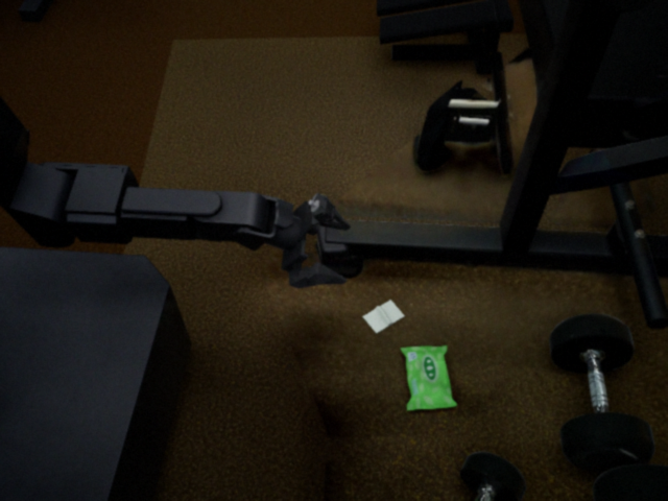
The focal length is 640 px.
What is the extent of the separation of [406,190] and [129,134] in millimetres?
773

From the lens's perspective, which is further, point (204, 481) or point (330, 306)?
point (330, 306)

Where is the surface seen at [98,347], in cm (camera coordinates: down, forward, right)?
(15.9, 105.2, -38.8)

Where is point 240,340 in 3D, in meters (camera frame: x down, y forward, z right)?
(0.191, 1.350, -0.198)

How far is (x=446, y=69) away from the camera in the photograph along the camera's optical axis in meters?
1.915

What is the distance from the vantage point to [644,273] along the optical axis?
127.4cm

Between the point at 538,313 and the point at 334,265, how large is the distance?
1.504ft

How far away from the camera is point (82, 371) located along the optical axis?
1026mm

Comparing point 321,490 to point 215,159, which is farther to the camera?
point 215,159

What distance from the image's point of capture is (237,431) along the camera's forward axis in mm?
1228

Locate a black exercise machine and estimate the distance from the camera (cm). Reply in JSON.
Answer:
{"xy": [453, 122], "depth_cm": 168.4}

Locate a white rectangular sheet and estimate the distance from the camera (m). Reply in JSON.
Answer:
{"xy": [375, 317], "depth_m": 1.378}

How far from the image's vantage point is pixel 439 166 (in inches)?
65.14

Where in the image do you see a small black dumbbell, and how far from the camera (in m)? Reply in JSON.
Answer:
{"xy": [487, 468], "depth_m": 1.077}

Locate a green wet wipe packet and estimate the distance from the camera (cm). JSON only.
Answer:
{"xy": [424, 374], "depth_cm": 126.4}

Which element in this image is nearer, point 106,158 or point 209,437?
point 209,437

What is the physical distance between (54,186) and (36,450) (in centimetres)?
39.5

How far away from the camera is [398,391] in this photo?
4.187 feet

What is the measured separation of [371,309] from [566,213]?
56.0 cm

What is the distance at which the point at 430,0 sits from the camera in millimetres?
1829

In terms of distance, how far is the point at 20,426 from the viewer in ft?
3.180
